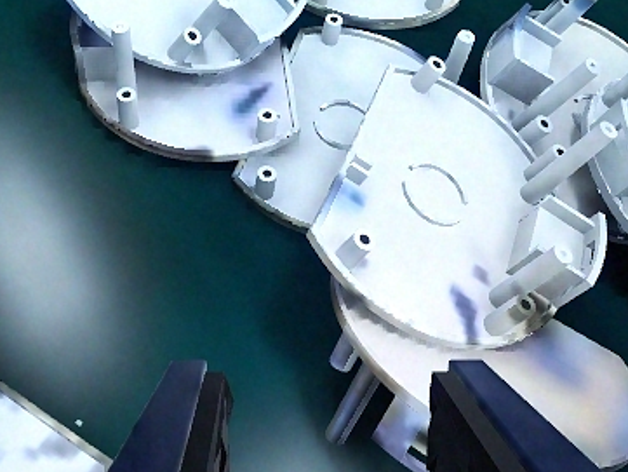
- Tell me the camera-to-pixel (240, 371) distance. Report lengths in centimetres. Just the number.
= 22.5
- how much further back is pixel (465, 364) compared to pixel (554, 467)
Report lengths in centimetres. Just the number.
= 2.7
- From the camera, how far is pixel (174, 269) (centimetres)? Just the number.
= 23.8
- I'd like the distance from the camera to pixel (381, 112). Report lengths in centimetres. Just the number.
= 23.4
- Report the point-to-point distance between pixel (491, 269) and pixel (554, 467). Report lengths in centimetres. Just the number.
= 16.1
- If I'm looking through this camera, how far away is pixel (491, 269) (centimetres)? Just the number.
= 22.3
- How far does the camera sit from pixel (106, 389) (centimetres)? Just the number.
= 21.7
